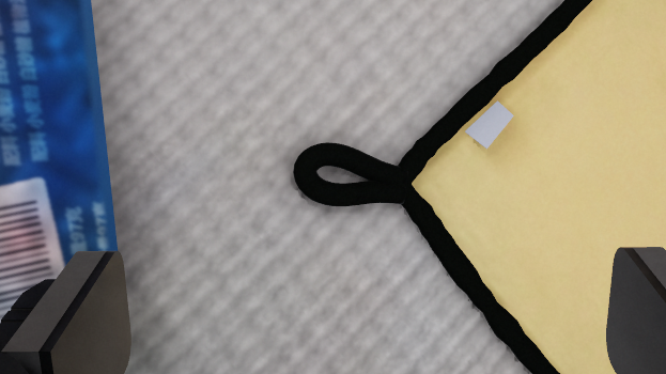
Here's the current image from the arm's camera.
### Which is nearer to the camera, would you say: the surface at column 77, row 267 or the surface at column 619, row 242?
In the comparison between the surface at column 77, row 267 and the surface at column 619, row 242, the closer to the camera is the surface at column 77, row 267.

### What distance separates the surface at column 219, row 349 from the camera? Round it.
Along the camera's viewing axis, the surface at column 219, row 349 is 29 cm out.

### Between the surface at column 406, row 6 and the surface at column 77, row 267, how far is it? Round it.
The distance from the surface at column 77, row 267 to the surface at column 406, row 6 is 21 cm.

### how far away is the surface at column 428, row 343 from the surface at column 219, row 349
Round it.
The vector from the surface at column 219, row 349 to the surface at column 428, row 343 has a length of 8 cm.

